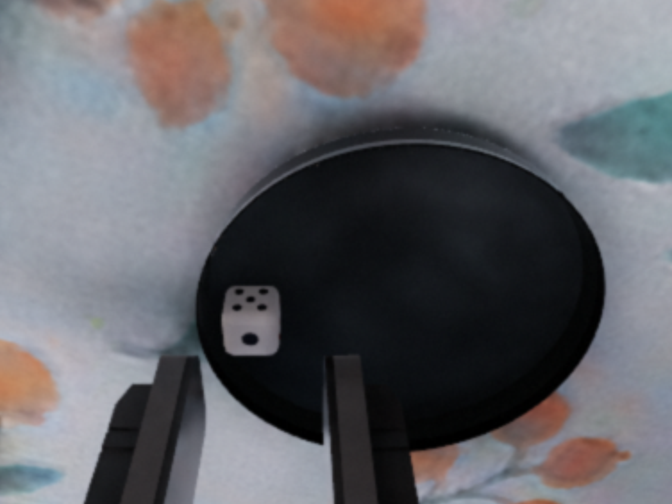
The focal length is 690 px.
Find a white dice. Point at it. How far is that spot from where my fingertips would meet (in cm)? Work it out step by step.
Where the fingertips would meet: pixel (261, 413), depth ≈ 13.2 cm
White dice: pixel (251, 320), depth ≈ 14.0 cm
Forward = object depth - fingertip depth = 14.0 - 13.2 = 0.8 cm
Right of the fingertips ≈ -0.3 cm
Down from the fingertips ≈ -1.7 cm
Distance = sqrt(forward^2 + right^2 + down^2) = sqrt(0.8^2 + (-0.3)^2 + (-1.7)^2) = 1.9 cm
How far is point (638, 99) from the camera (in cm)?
12.8
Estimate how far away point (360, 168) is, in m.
0.132
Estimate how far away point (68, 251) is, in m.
0.149
